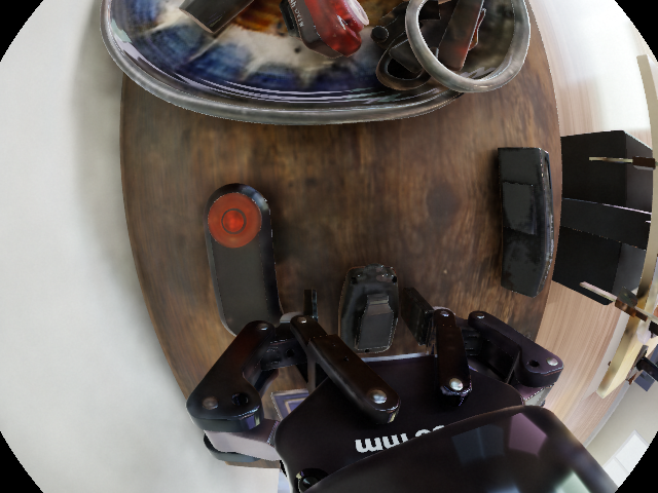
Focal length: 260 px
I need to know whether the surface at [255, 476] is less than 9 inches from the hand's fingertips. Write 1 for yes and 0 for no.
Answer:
0
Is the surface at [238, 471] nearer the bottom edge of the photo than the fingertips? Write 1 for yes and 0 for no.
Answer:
1
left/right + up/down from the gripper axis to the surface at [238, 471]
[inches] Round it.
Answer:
6 inches left and 11 inches down
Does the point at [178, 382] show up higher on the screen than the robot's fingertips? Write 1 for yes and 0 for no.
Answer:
0
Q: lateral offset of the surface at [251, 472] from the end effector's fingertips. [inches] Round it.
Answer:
6 inches left
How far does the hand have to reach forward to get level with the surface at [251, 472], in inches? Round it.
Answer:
2 inches
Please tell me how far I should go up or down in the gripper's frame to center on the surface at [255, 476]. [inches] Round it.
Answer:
15 inches down
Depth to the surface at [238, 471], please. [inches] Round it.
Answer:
10 inches
